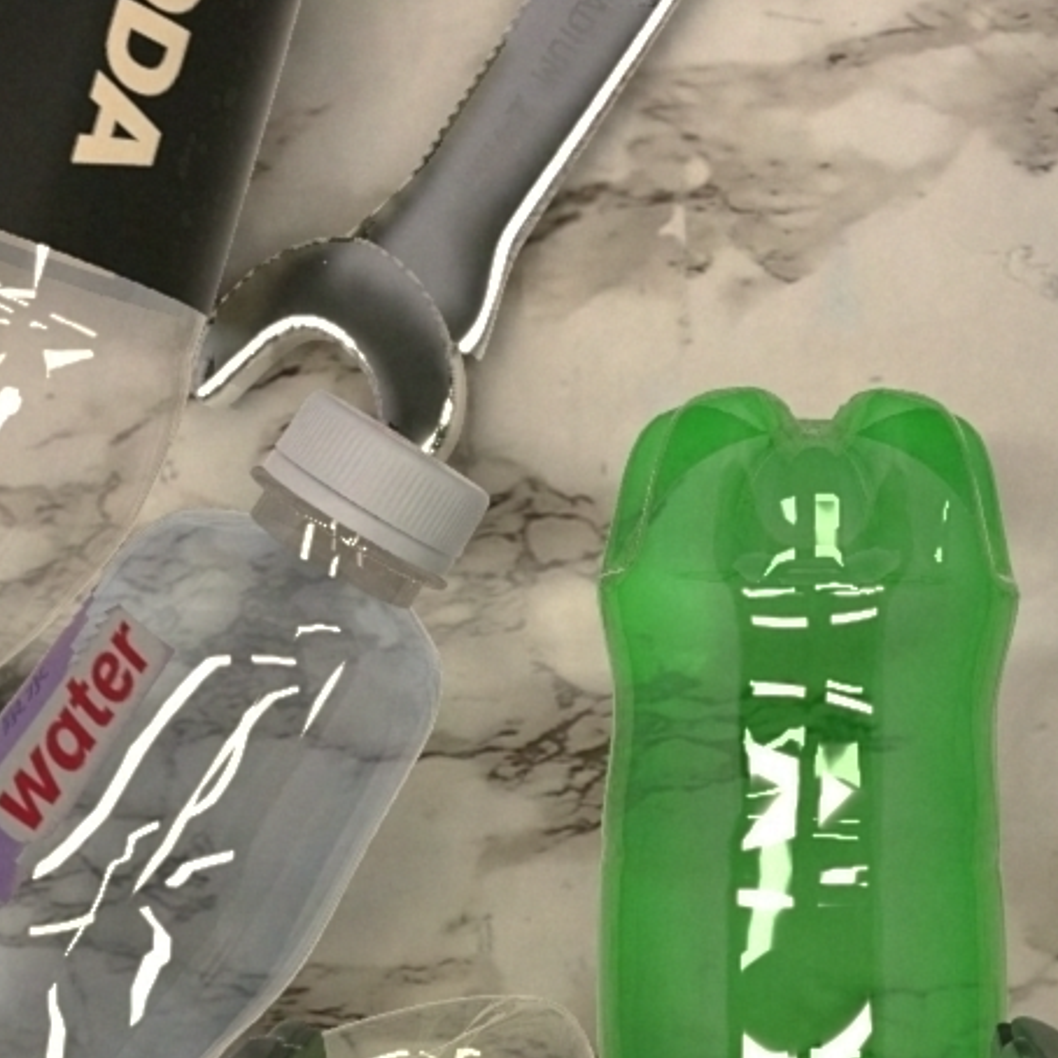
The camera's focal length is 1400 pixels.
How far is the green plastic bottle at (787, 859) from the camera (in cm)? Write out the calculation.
Real size ≈ 5.5 cm
Edge pixels: (601, 859), (999, 859)
Size in pixels = 999 − 601 = 398 px
Depth = focal length × real size ÷ size in pixels = 1400 × 5.5 ÷ 398 = 19.3 cm
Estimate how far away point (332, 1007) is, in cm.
24.6
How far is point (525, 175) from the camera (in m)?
0.23
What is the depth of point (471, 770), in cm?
24.4
